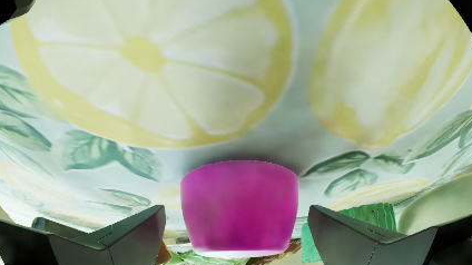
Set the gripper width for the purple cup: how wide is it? 4.9 cm
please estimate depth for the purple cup 7.8 cm
